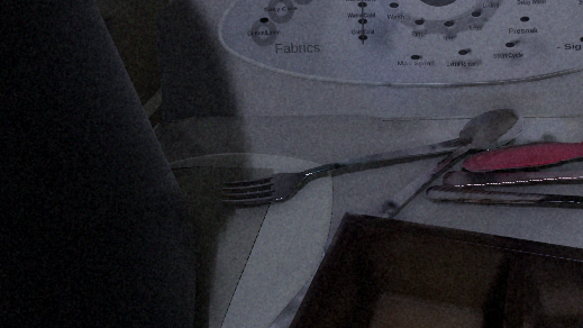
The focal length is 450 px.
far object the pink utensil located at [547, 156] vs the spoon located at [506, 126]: the spoon
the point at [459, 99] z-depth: 33.1 centimeters
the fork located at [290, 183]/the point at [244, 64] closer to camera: the fork located at [290, 183]
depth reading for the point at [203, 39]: 38.8 centimeters
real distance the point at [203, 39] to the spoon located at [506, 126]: 25.2 centimeters
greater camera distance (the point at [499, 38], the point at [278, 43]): the point at [278, 43]
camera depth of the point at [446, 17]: 32.0 centimeters
